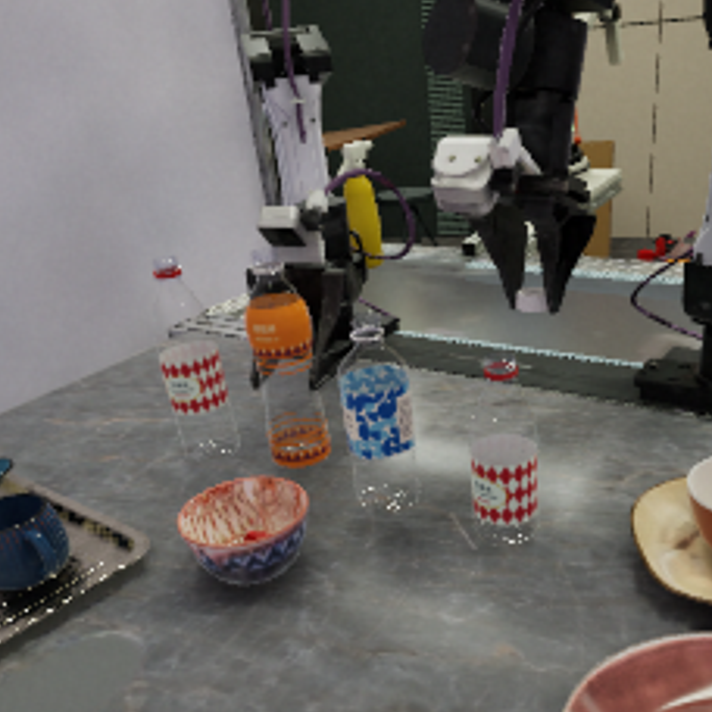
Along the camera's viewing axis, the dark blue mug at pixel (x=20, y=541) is 69.5cm out.
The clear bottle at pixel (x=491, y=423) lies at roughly 64.4cm from the camera.
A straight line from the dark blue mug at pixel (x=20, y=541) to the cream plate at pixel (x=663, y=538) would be 56.0cm long.
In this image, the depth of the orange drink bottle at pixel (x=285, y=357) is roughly 78.7cm.
